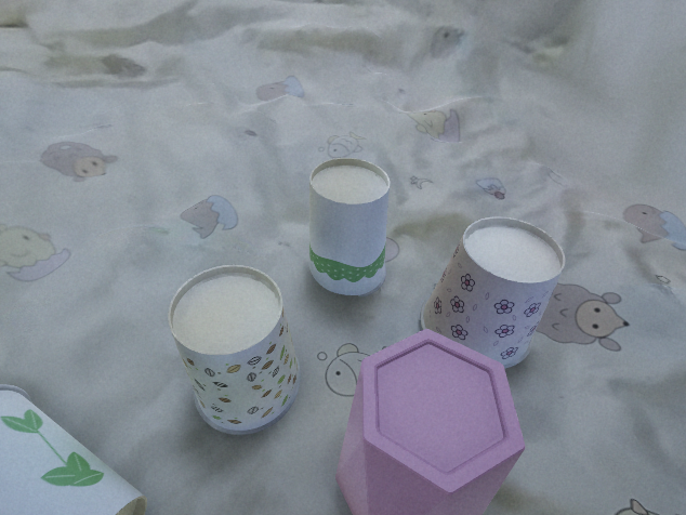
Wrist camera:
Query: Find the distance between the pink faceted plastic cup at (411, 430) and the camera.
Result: 12.1 cm
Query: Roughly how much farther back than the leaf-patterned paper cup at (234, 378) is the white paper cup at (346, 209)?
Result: 5.6 cm
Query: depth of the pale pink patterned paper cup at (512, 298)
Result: 21.1 cm
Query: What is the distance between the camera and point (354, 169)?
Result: 26.8 cm
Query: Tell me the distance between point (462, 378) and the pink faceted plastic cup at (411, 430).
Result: 2.5 cm
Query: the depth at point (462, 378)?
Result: 13.2 cm
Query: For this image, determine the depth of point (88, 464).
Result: 15.5 cm
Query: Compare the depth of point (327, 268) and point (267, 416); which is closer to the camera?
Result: point (267, 416)
